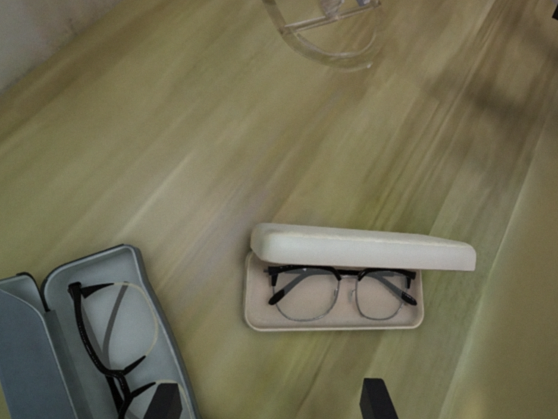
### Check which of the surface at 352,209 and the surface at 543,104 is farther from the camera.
the surface at 543,104

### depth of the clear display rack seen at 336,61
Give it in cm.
30.3 centimetres

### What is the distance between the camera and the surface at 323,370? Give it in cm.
24.4 centimetres

